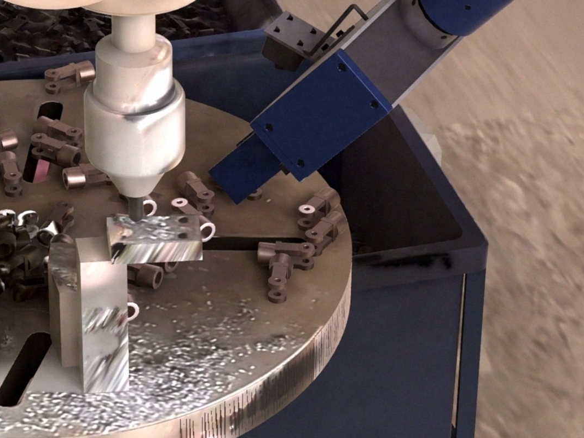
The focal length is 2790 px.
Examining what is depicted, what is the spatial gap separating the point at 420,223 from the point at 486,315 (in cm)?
105.6

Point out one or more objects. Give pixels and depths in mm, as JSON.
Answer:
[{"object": "drill chuck", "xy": [115, 129], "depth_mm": 1413}, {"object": "metal drilling jig", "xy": [104, 358], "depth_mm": 1509}]

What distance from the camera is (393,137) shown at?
2078 millimetres

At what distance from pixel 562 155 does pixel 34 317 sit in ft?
6.090

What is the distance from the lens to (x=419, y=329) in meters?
1.974

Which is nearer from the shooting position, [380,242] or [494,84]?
[380,242]

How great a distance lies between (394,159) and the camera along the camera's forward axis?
208.0 cm

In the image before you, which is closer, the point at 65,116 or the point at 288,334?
the point at 288,334

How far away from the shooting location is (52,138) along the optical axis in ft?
5.627

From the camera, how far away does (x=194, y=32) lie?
242.1 cm

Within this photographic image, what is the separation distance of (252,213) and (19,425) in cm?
24.4

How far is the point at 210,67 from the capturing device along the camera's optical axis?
214.0cm

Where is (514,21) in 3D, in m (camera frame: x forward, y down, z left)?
(3.642, -0.258, -0.290)

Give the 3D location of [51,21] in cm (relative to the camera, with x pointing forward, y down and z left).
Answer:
(241.5, -17.1, 20.9)

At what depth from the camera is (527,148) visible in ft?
11.092

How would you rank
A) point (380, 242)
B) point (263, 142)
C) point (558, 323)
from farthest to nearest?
point (558, 323) > point (380, 242) > point (263, 142)

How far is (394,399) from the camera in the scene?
6.573 feet

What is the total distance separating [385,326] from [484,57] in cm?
163.4
